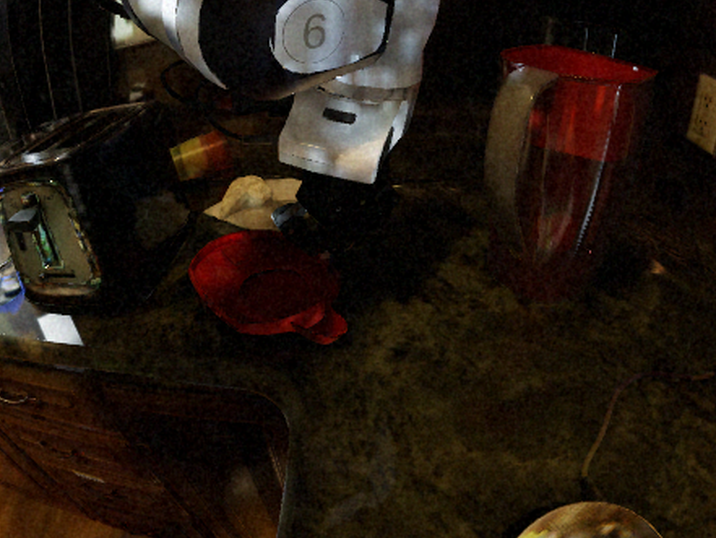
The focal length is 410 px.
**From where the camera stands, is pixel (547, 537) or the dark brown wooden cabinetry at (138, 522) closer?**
Pixel (547, 537).

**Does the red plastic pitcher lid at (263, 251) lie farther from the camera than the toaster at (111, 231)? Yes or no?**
Yes.

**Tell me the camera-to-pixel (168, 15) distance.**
0.162 m.

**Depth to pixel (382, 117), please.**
0.248 m.

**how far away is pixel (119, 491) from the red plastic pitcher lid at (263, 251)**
0.601 m.

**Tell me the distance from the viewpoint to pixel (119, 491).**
0.638 m.

